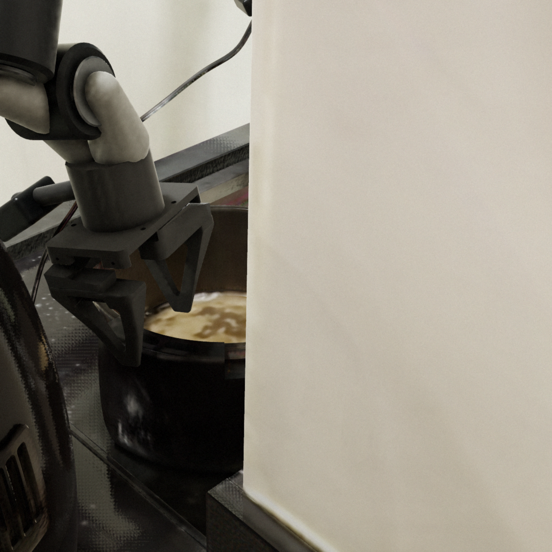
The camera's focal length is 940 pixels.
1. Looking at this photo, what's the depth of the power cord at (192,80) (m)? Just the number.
0.663
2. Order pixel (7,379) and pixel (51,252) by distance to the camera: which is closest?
pixel (7,379)
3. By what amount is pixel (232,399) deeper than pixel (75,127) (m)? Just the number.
0.127
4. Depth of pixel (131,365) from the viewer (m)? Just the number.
0.663
